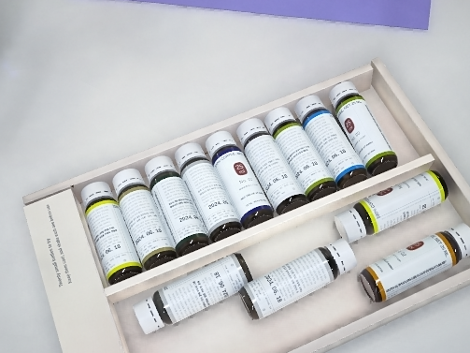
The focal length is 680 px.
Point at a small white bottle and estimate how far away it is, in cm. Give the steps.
Location: (388, 286)
Edge pixels: (364, 289), (455, 243)
Apparent span = sqrt((455 - 364)**2 + (289 - 243)**2) = 102 px
Actual span ~ 6.6 cm
Depth = focal length * actual span / apparent span = 680 * 6.6 / 102 = 44.0 cm
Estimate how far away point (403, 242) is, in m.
0.47
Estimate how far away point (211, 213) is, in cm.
46.7
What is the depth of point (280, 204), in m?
0.47
